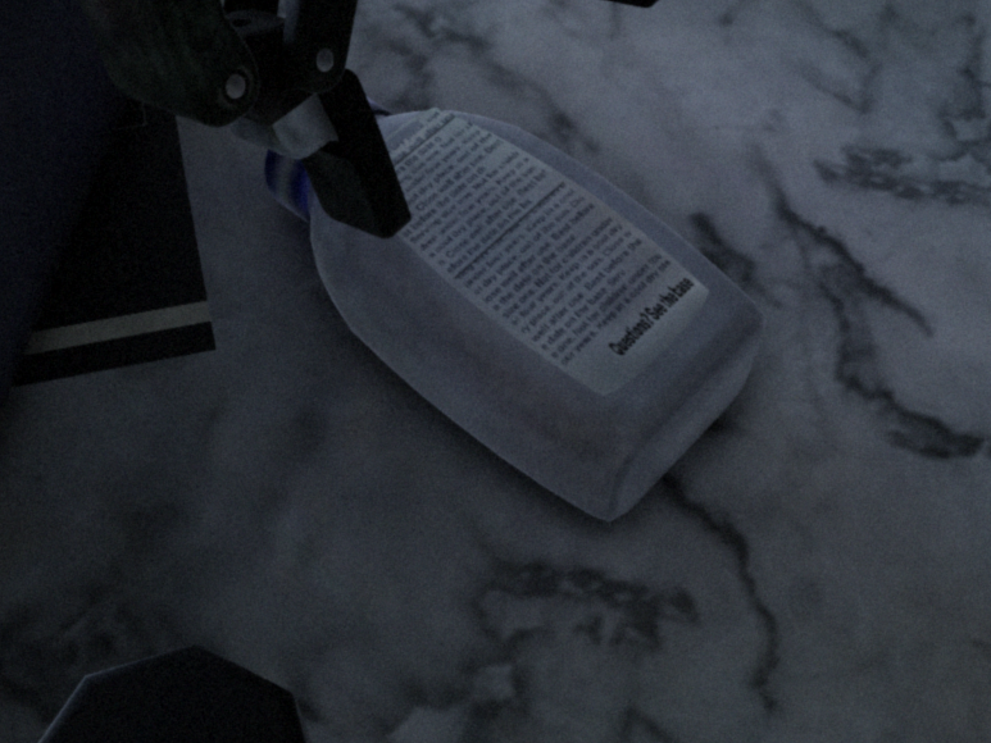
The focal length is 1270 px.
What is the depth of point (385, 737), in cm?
29.1
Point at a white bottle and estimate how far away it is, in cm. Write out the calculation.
Pixel: (489, 300)
Edge pixels: (432, 404), (610, 182)
Apparent span = sqrt((610 - 432)**2 + (404 - 182)**2) = 285 px
Physical span ~ 7.3 cm
Distance = focal length * physical span / apparent span = 1270 * 7.3 / 285 = 32.5 cm
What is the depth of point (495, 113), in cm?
39.2
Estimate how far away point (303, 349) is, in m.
0.345
